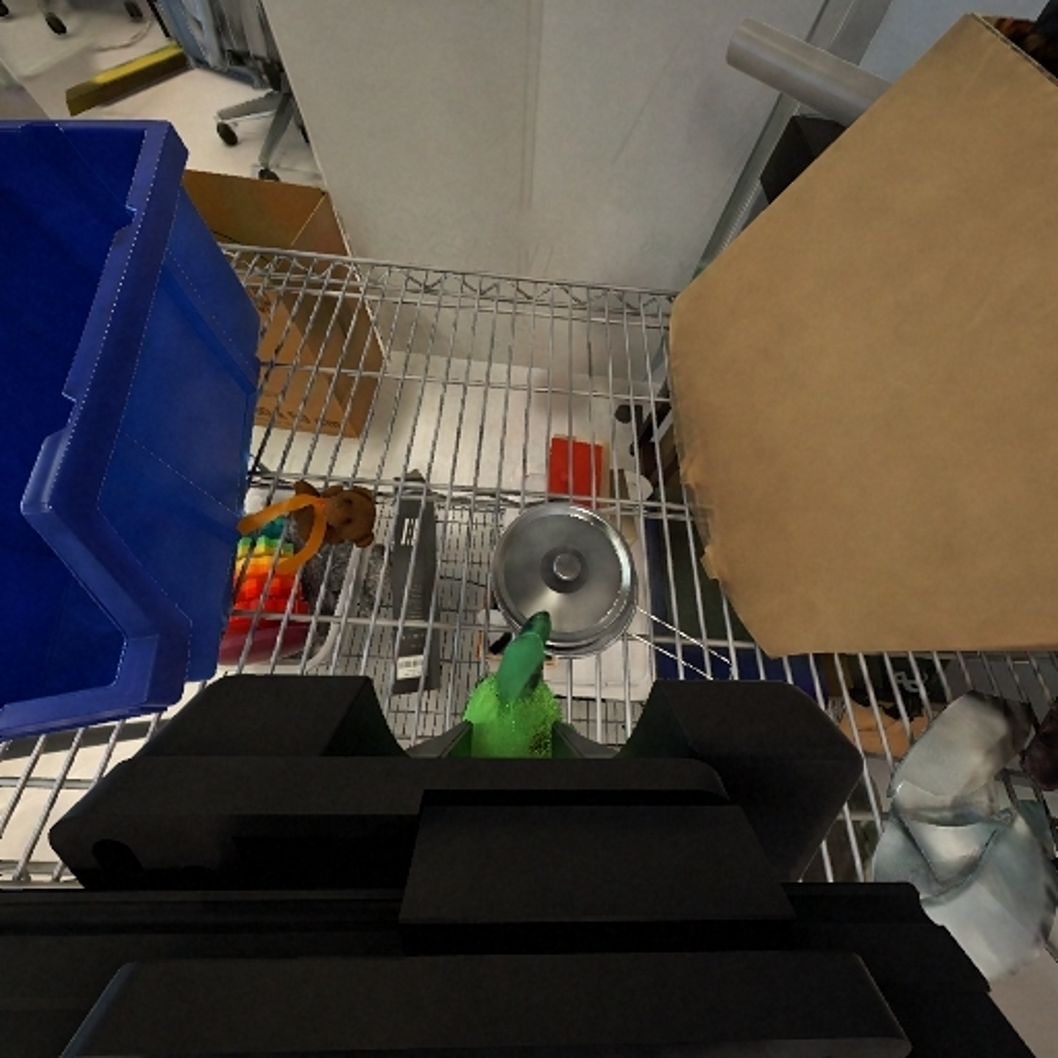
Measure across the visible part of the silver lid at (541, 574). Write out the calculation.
Physical size ≈ 9.9 cm
Endpoints: (490, 574), (635, 574)
Size in the image = 635 - 490 = 145 px
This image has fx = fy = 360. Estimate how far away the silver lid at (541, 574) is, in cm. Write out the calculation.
Depth = focal length * physical size / size in the image = 360 * 9.9 / 145 = 24.6 cm
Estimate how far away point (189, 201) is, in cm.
25.9
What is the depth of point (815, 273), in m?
0.263
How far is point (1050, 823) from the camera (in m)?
0.239
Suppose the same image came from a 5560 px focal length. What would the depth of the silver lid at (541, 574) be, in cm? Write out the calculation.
Depth = focal length * physical size / size in the image = 5560 * 9.9 / 145 = 379.6 cm
